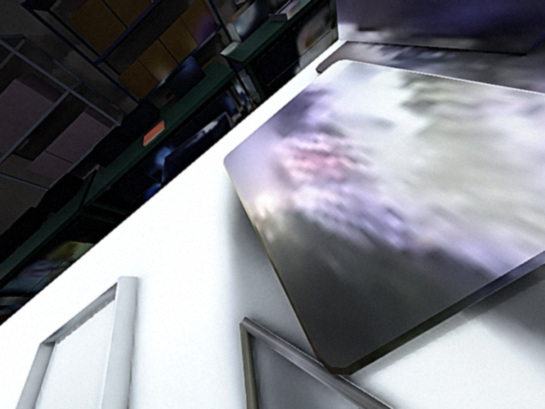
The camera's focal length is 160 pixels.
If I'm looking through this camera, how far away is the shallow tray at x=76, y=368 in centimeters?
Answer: That's 11.4 centimeters.
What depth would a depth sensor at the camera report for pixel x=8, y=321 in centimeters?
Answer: Roughly 21.1 centimeters from the viewpoint.
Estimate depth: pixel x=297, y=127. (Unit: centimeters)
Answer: Estimated at 11.4 centimeters.
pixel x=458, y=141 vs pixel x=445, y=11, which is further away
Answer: Farther: pixel x=445, y=11
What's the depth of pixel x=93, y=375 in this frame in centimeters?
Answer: Estimated at 10.4 centimeters.
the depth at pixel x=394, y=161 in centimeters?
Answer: About 7.4 centimeters.
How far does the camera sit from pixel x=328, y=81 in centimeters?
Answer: It's about 12.1 centimeters away.
